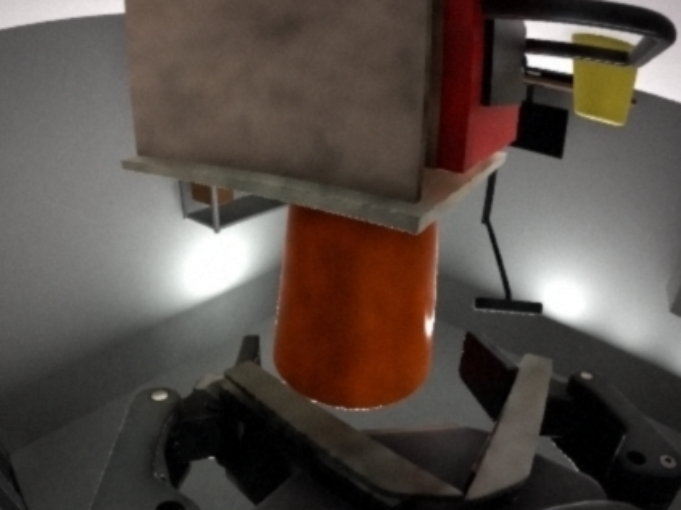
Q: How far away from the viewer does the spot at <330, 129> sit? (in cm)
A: 12.1 cm
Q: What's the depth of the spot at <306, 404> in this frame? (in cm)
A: 8.6 cm
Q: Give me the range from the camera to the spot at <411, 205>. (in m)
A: 0.115 m
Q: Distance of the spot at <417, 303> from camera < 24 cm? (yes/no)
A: Yes
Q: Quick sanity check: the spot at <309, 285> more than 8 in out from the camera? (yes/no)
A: No
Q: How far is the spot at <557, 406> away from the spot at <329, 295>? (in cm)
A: 8.9 cm
